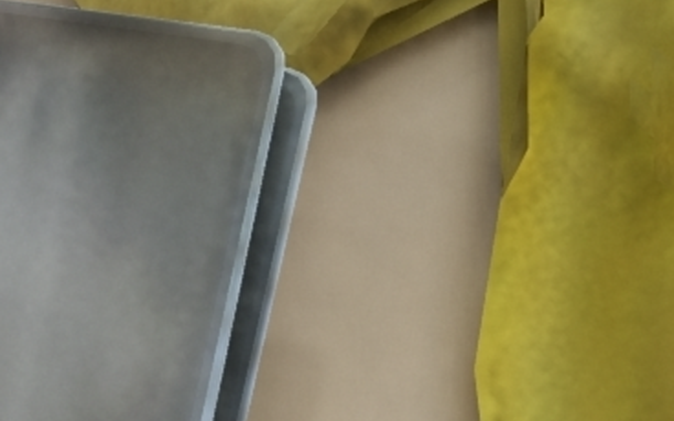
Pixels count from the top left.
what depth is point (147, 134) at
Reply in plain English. Roughly 10.2 cm from the viewpoint.
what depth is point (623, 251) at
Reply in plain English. Roughly 14.0 cm from the viewpoint.
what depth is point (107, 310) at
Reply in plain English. Roughly 10.3 cm from the viewpoint.
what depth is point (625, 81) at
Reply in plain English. Roughly 13.8 cm from the viewpoint.
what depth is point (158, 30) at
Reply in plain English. Roughly 10.2 cm from the viewpoint.
